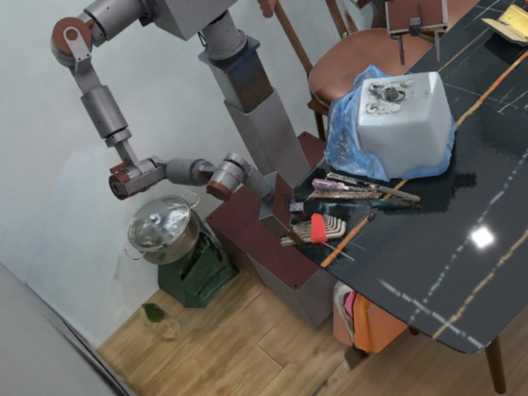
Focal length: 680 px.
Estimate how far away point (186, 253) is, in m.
2.657
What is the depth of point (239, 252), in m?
2.661
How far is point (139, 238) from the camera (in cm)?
263.9
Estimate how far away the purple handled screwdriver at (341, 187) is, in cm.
199.9
